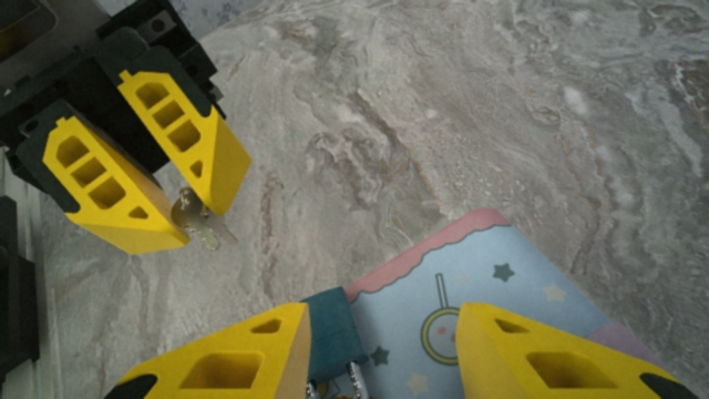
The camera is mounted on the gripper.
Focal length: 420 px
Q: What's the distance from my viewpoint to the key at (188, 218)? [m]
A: 0.161 metres
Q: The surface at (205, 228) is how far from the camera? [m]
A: 0.157 metres
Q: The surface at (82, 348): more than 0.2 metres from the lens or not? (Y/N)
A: Y
